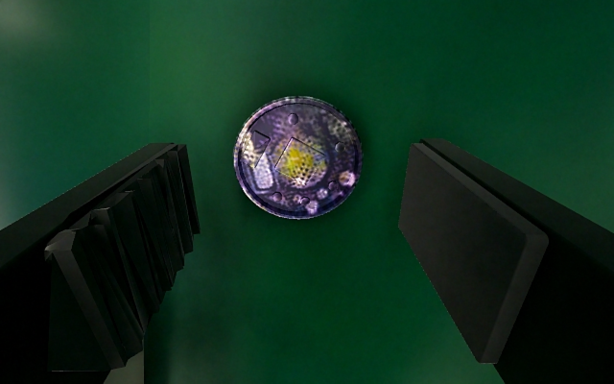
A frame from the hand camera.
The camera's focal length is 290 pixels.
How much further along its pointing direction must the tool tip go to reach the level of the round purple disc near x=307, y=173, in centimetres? 1.6 centimetres more.
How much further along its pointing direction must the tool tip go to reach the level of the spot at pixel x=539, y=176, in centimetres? 2.3 centimetres more.
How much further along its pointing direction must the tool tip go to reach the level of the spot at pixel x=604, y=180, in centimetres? 2.4 centimetres more.
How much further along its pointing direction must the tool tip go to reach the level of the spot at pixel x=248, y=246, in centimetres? 2.3 centimetres more.
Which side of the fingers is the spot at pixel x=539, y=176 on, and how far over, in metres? Around 0.093 metres right.
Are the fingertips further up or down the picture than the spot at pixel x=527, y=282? In the picture, the fingertips appear further up.
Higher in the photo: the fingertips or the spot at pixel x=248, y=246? In the photo, the fingertips appear higher than the spot at pixel x=248, y=246.
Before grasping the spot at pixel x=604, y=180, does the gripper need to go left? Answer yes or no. no
